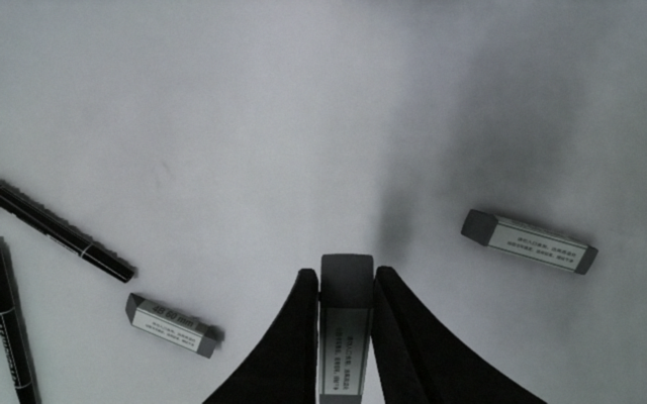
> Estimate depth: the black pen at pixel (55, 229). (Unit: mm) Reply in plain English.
It's about 222 mm away.
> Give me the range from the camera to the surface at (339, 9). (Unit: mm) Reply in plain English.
Close to 178 mm.
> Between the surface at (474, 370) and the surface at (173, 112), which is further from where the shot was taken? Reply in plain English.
The surface at (173, 112), I'd say.
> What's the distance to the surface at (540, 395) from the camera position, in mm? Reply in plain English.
Maybe 230 mm.
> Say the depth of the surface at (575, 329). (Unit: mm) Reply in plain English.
Estimated at 215 mm.
